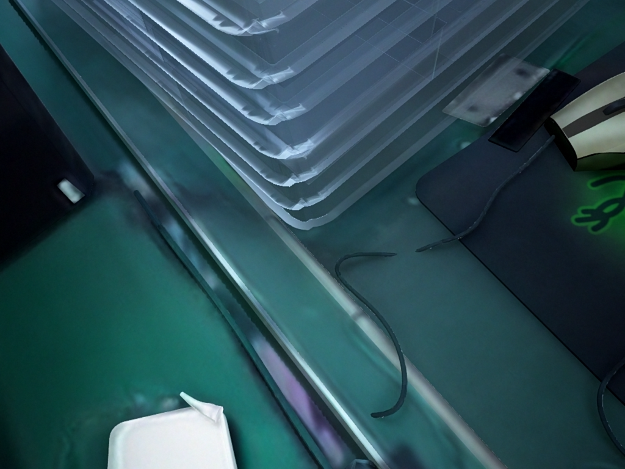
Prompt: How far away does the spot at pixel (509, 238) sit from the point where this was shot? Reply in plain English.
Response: 30.6 centimeters, roughly.

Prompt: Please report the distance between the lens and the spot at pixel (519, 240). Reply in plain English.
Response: Roughly 30.5 centimeters from the viewpoint.

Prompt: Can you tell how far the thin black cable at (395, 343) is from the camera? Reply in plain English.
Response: 25.7 centimeters.

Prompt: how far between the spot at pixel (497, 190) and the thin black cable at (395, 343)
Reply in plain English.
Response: I get 12.7 centimeters.

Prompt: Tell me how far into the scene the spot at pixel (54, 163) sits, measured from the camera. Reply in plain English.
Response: Its depth is about 31.8 centimeters.

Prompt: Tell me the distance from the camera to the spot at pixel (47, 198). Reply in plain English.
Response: About 32.8 centimeters.

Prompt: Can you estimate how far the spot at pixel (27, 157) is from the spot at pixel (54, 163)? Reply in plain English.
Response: Approximately 1.7 centimeters.

